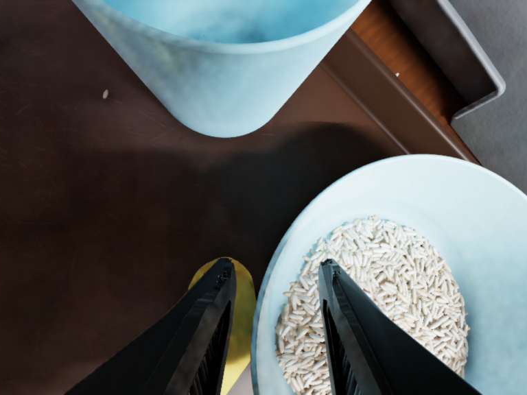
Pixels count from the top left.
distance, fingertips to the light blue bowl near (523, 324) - 0.104 metres
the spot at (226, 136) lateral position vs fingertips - 0.024 metres left
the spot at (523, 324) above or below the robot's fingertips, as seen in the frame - below
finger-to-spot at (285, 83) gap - 0.059 metres
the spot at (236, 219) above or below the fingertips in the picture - above
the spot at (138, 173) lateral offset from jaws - 0.062 metres left
